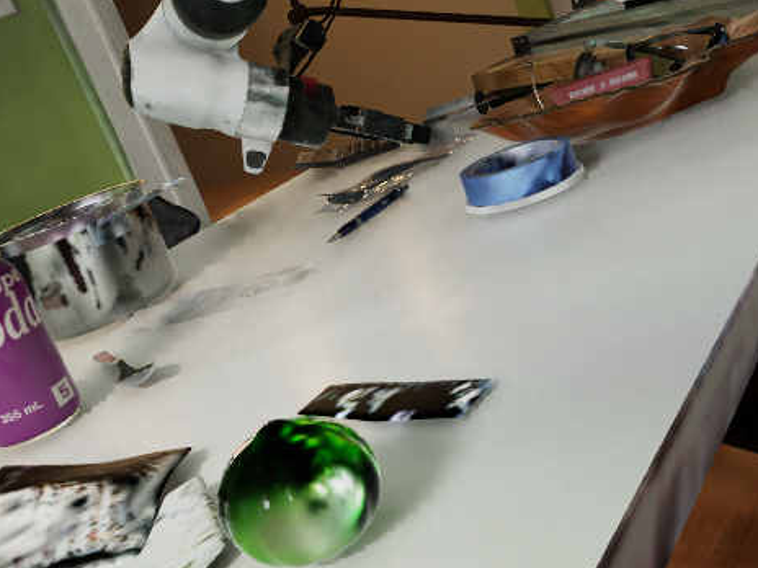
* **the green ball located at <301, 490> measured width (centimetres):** 6.2
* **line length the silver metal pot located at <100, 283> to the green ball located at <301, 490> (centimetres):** 56.0
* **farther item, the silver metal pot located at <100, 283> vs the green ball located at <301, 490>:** silver metal pot
